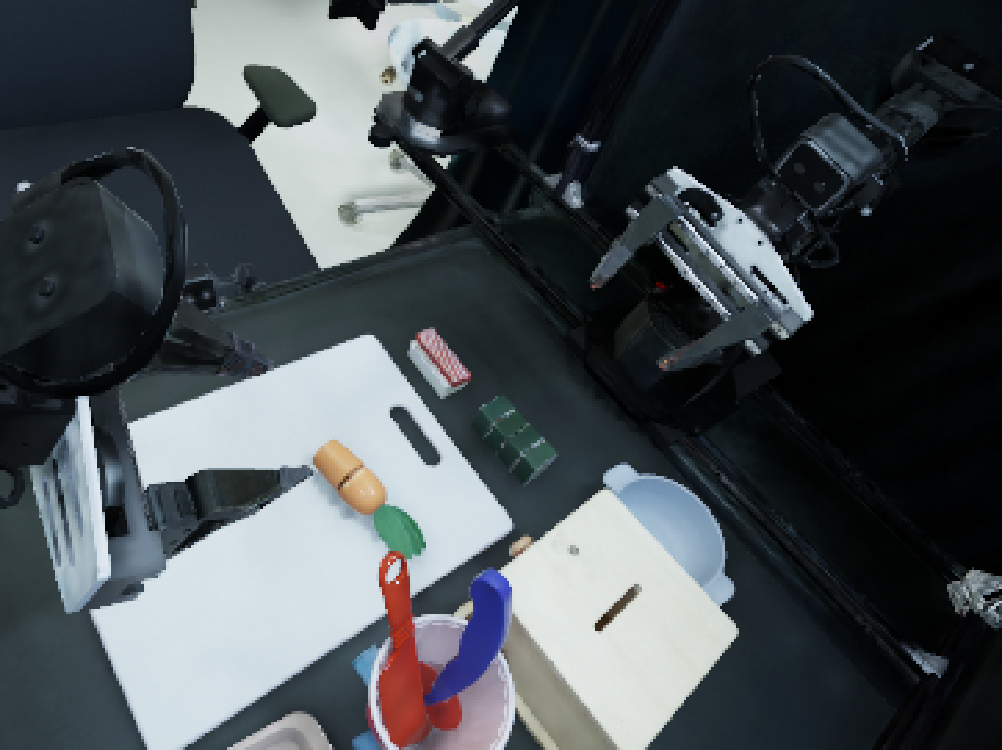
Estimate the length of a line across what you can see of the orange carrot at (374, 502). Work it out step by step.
True span ≈ 9.0 cm
Edge pixels: (350, 478), (420, 548)
Span in pixels = √((420 − 350)² + (548 − 478)²) = 99 px
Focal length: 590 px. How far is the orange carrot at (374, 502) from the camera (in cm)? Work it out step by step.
Depth = focal length × true span ÷ span in pixels = 590 × 9.0 ÷ 99 = 53.6 cm
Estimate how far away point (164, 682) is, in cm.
44.9
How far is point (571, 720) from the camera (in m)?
0.451
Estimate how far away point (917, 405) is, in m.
0.670
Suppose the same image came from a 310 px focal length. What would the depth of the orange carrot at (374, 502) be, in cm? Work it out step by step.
Depth = focal length × true span ÷ span in pixels = 310 × 9.0 ÷ 99 = 28.2 cm
